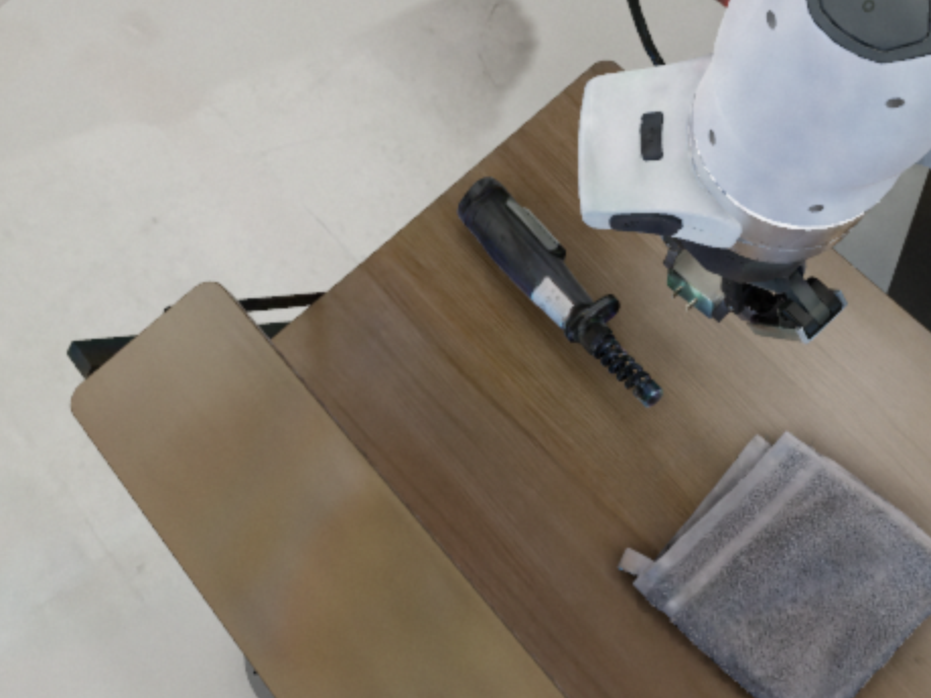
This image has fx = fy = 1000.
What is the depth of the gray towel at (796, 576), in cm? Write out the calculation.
True size ≈ 17.8 cm
Endpoints: (706, 495), (889, 659)
Size in the image = √((889 - 706)² + (659 - 495)²) = 246 px
Depth = focal length · true size / size in the image = 1000 · 17.8 / 246 = 72.4 cm
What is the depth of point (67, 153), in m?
1.89
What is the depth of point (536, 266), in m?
0.83
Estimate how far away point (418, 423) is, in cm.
85.5
